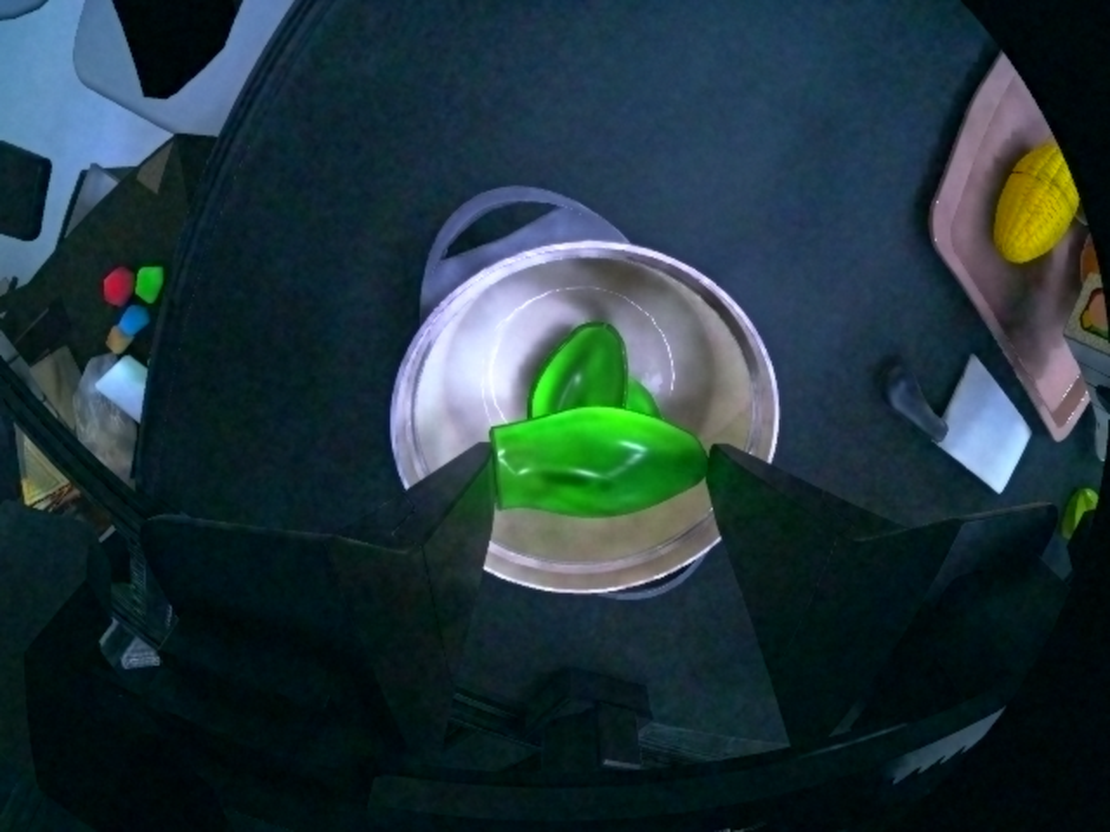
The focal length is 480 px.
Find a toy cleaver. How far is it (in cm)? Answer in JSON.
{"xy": [977, 403], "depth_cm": 18.6}
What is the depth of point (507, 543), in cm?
16.5
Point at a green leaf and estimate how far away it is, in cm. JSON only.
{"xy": [576, 474], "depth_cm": 10.6}
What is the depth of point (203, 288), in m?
0.172
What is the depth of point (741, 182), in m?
0.156
